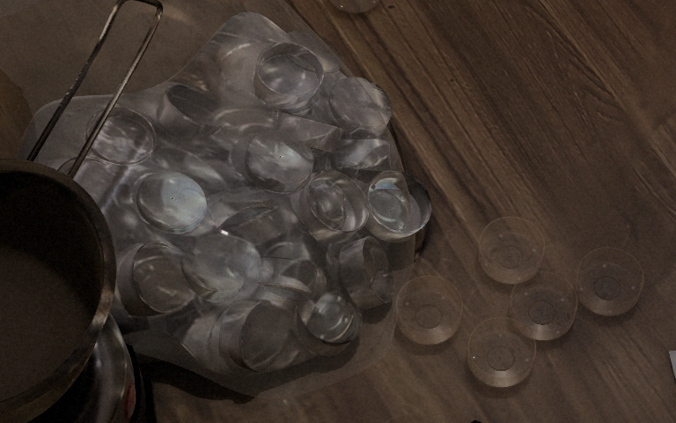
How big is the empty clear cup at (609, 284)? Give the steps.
Actual size ≈ 3.9 cm
Edge pixels: (609, 247), (609, 316)
Apparent size = 316 − 247 = 69 px
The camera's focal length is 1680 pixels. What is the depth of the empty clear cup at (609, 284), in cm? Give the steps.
Distance = focal length × actual size ÷ apparent size = 1680 × 3.9 ÷ 69 = 95.0 cm
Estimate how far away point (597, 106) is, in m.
1.008
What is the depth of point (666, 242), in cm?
96.0
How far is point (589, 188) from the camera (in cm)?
97.9
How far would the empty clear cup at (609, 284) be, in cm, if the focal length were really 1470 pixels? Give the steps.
Distance = focal length × actual size ÷ apparent size = 1470 × 3.9 ÷ 69 = 83.1 cm
